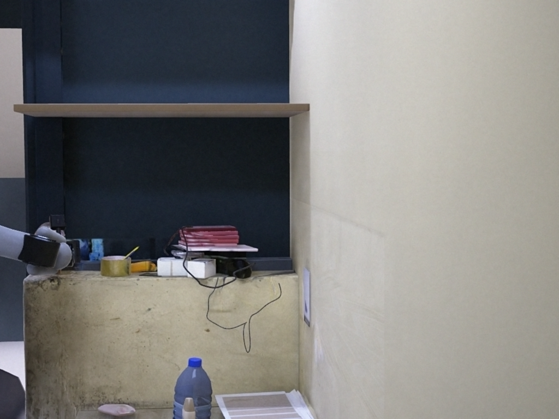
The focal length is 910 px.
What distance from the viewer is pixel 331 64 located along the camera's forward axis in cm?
207.3

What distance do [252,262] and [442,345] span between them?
162.8cm

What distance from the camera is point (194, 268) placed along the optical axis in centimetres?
264.8

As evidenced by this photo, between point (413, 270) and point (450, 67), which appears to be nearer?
point (450, 67)

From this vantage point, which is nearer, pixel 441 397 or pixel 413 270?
pixel 441 397

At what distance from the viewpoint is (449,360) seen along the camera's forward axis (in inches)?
46.74

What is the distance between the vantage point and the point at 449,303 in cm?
118.2

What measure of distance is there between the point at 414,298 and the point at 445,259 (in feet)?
0.576

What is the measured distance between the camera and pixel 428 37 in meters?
1.265

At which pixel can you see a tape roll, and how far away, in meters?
(117, 266), 2.647 meters

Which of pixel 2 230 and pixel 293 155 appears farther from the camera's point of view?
pixel 293 155

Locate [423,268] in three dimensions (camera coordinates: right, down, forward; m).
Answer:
(0.206, 0.084, 1.304)

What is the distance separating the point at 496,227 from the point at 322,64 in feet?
4.096

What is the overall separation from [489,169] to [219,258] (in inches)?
69.73

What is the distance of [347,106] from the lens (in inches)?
73.94

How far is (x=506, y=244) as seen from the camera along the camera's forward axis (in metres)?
0.972

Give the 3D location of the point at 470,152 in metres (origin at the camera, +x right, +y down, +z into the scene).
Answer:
(0.228, -0.068, 1.089)

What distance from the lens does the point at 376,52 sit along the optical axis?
1595 mm
